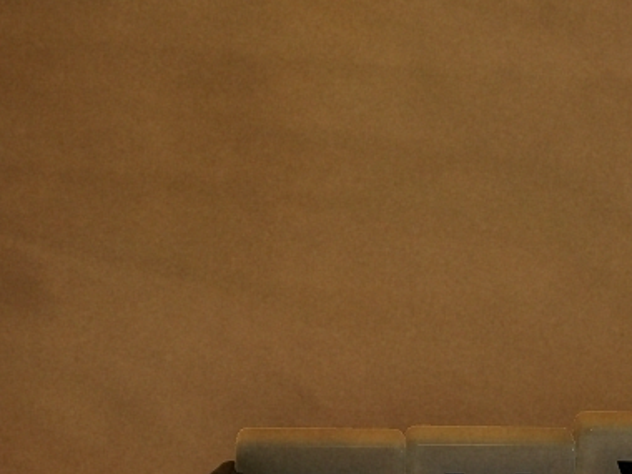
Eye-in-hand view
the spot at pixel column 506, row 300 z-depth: 15.8 cm.
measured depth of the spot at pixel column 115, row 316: 16.1 cm.
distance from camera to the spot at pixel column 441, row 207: 15.2 cm.
